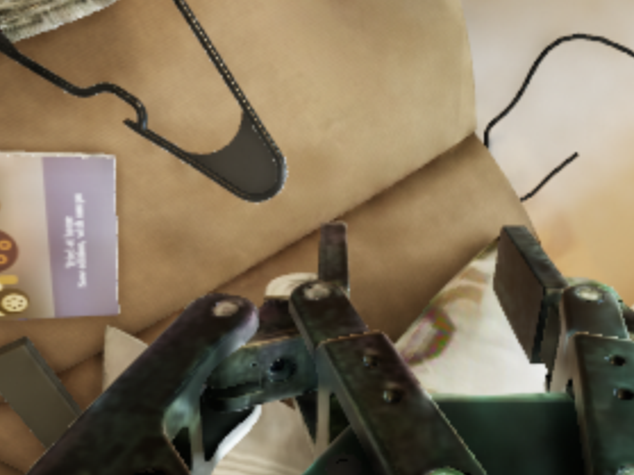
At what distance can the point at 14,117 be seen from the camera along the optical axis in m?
0.462

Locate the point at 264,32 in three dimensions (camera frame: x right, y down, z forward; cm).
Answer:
(-4.2, -16.8, 48.7)

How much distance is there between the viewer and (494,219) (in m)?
0.661

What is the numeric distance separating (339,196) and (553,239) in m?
0.917

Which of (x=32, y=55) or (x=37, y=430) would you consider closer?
(x=32, y=55)

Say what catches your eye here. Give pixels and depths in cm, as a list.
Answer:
- dark grey block (30, 392): 55.9 cm
- black plastic hanger (255, 151): 39.1 cm

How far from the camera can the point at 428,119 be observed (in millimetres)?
582

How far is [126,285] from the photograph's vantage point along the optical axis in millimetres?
555

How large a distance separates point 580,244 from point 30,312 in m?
1.212

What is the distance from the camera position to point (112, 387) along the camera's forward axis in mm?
98

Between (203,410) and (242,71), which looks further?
(242,71)

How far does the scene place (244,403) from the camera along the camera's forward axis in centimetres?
12.4

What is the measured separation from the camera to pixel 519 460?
0.086m

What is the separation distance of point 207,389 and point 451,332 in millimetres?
473

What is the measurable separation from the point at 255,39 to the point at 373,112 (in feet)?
0.428

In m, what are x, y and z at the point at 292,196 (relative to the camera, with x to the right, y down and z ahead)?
(-0.022, -0.039, 0.565)

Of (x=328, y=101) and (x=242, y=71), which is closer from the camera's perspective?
(x=242, y=71)

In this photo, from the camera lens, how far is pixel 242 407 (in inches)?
4.88
